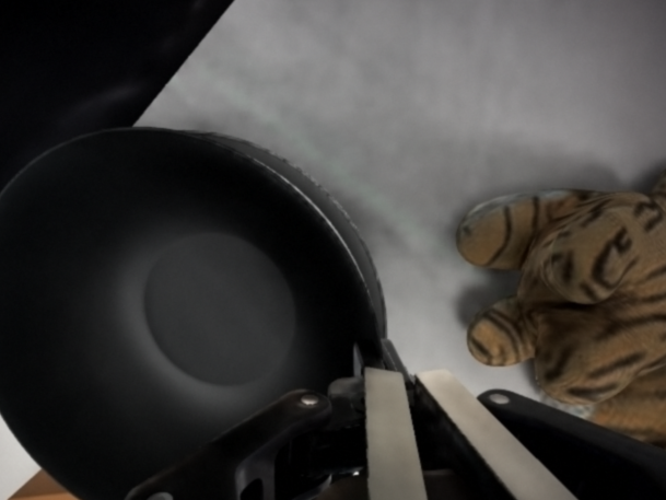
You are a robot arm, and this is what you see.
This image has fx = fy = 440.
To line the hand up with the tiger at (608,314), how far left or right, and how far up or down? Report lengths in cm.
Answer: Right by 8.9 cm, up by 1.9 cm
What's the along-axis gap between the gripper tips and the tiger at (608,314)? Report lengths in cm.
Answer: 0.5 cm
